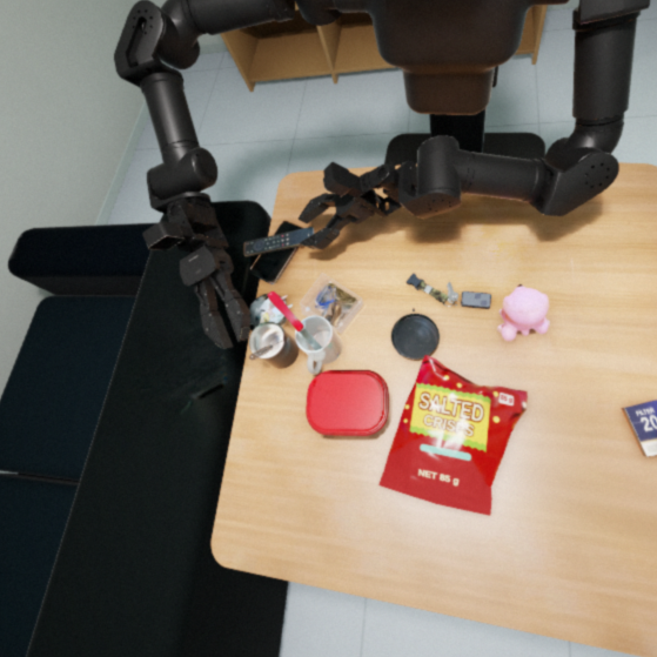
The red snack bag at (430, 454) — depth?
79.3 cm.
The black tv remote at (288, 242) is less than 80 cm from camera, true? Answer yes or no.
No.
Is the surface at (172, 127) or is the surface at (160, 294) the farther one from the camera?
The surface at (160, 294).
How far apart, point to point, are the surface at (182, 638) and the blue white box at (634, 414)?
95.0 cm.
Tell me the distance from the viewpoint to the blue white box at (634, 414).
73.9 cm.
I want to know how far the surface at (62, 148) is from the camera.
203.7 cm.
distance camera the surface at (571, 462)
76.2 cm.
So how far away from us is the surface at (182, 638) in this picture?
92.3 cm.
